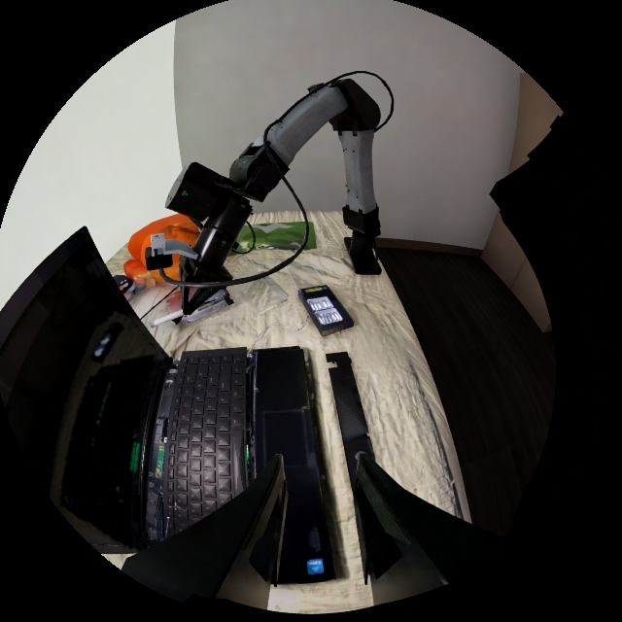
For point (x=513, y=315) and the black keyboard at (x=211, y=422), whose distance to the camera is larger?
Point (x=513, y=315)

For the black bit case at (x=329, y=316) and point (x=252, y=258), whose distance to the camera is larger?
Point (x=252, y=258)

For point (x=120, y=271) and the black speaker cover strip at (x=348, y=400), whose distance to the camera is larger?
Point (x=120, y=271)

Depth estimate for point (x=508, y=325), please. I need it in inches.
41.2 in

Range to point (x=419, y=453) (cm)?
23.5 cm

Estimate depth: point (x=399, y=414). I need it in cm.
28.2 cm

